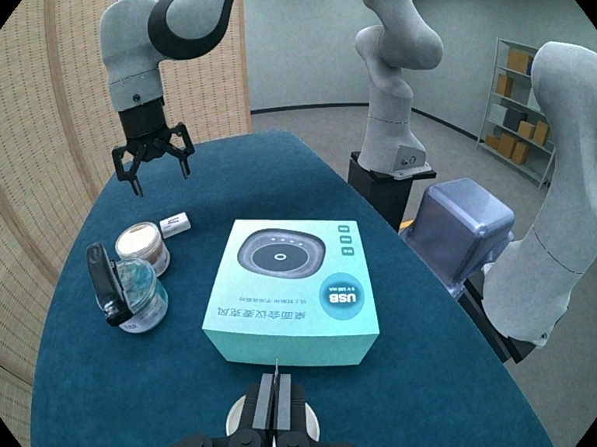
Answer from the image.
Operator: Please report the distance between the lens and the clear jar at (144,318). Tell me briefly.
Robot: Depth: 26.6cm.
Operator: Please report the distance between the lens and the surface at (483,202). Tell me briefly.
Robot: Depth: 47.8cm.
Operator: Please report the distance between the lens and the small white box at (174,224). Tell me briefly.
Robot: Depth: 44.5cm.
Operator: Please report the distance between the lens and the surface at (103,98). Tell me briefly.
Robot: Depth: 78.4cm.
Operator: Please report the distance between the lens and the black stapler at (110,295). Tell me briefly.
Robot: Depth: 21.6cm.
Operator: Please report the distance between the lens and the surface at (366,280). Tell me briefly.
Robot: Depth: 24.3cm.
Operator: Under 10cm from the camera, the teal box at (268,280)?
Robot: No
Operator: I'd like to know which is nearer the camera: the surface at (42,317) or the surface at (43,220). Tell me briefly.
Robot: The surface at (42,317) is nearer the lens.
